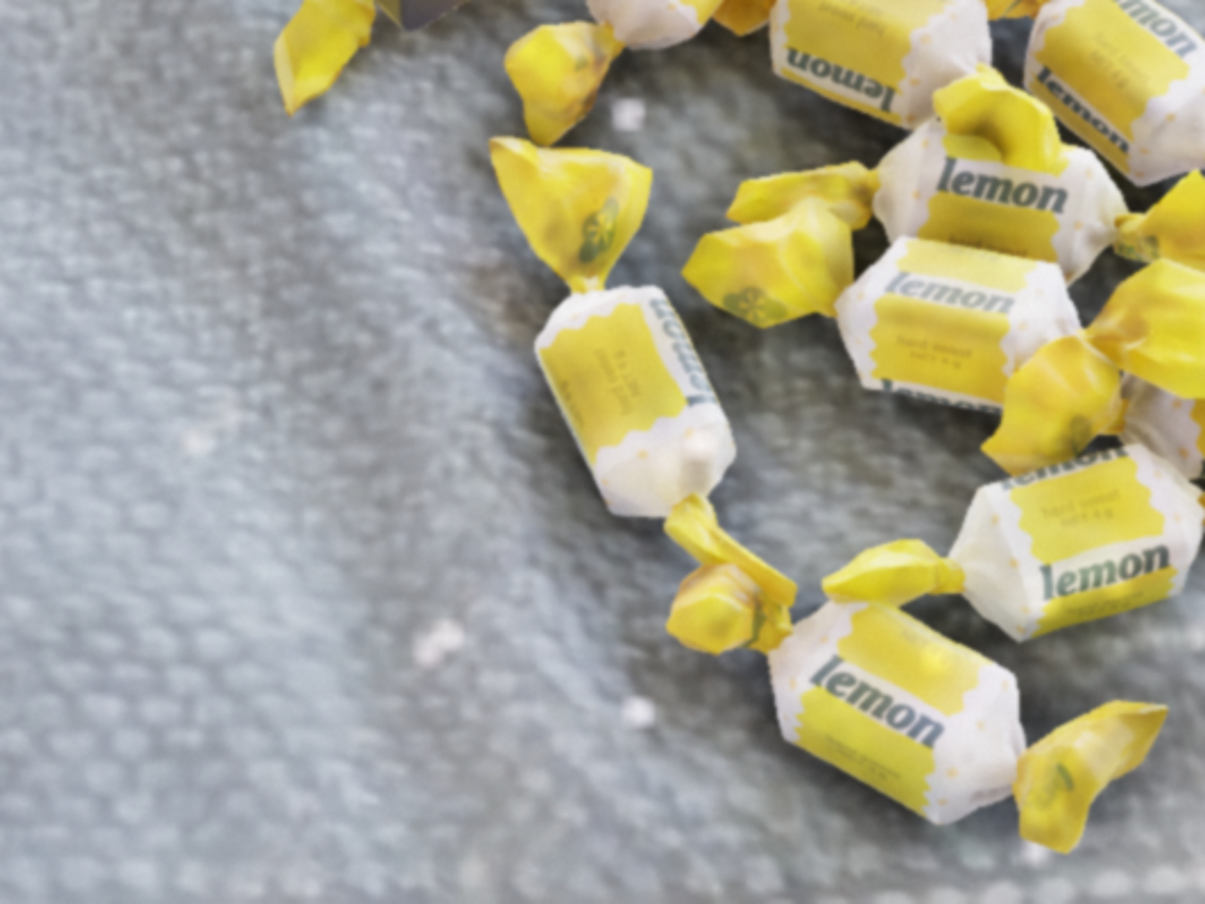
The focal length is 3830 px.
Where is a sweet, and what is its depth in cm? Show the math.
Pixel: (587, 207)
Edges: (557, 401), (695, 353)
Apparent span = sqrt((695 - 557)**2 + (401 - 353)**2) = 146 px
Actual span ~ 1.5 cm
Distance from the camera = focal length * actual span / apparent span = 3830 * 1.5 / 146 = 39.3 cm
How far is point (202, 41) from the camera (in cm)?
42.2
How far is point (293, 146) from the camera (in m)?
0.414
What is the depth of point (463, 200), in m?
0.414
